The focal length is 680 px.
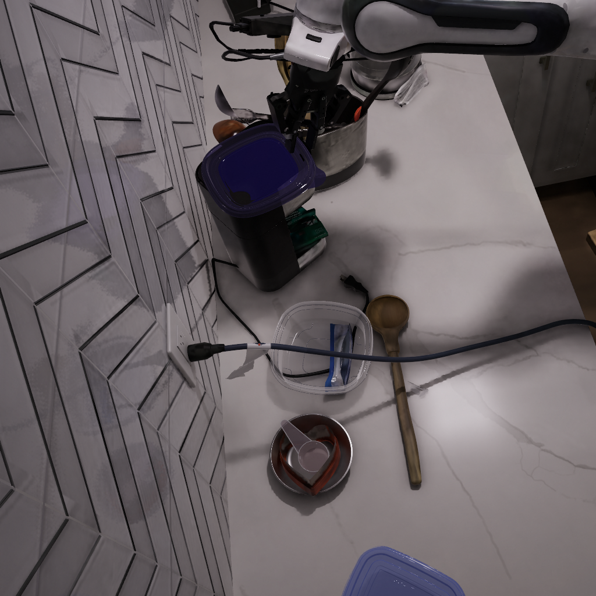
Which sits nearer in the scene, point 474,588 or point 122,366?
point 122,366

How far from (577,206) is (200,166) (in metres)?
1.667

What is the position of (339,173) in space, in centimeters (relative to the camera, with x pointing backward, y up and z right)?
(-134.8, 24.8, 8.3)

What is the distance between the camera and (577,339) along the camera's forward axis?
113.4 centimetres

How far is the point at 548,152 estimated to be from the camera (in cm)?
212.1

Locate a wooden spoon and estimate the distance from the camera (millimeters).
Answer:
(386,317), 1203 millimeters

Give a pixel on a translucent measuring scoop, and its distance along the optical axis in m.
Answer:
(307, 460), 1.094 m

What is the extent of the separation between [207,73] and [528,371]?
39.91 inches

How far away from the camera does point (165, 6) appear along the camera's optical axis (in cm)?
130.7

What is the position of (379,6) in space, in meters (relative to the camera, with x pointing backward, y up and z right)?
(-0.779, 0.334, 0.094)

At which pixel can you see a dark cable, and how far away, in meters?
(369, 357), 1.042 meters

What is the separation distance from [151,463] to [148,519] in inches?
2.52

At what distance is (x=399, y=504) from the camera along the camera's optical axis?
3.423 ft

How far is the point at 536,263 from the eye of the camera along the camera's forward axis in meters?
1.218

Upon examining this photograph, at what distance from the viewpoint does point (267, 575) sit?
102.1cm

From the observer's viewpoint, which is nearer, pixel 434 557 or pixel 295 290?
pixel 434 557

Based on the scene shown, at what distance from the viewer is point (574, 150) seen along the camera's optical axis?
2134mm

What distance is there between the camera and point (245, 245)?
115.1 cm

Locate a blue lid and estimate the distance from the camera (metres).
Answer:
[245, 166], 1.103 metres

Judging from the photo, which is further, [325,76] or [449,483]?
[449,483]

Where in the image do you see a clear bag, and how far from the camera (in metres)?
(417, 82), 1.470 metres

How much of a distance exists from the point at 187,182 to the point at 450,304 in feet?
1.702
